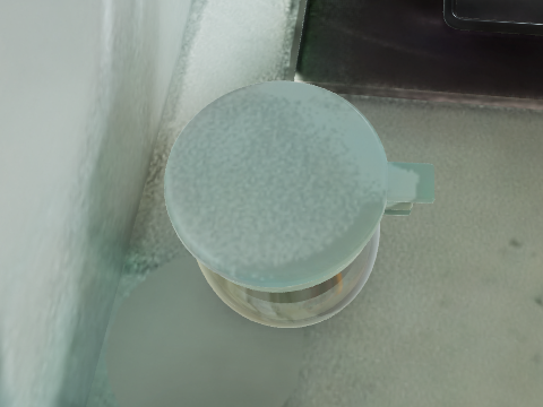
- In this picture, how far from the camera is the surface at (370,6)?
- 0.360 meters.
- whats closer to the camera the surface at (370,40) or the surface at (328,121)
- The surface at (328,121).
- Checking: how far is the seasoning jar at (278,157) from the surface at (198,187)?
- 0.032 meters.
- From the camera, how far is the seasoning jar at (278,157)?
- 0.227 meters.
- As seen in the photo, which lies farther from the camera: the surface at (320,58) or the surface at (175,161)?
- The surface at (320,58).
- distance from camera to the surface at (198,187)?
- 0.226 meters.
- Estimate how far from the lens the surface at (284,136) is.
- 0.231 meters.
